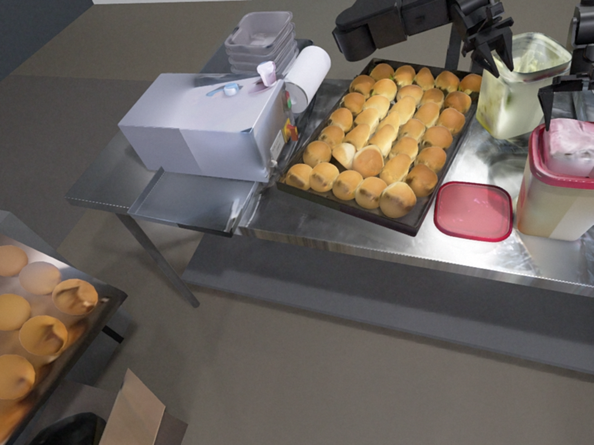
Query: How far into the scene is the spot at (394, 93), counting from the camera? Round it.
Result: around 125 cm
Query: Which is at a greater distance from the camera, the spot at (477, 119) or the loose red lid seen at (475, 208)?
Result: the spot at (477, 119)
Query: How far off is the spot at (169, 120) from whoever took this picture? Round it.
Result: around 106 cm
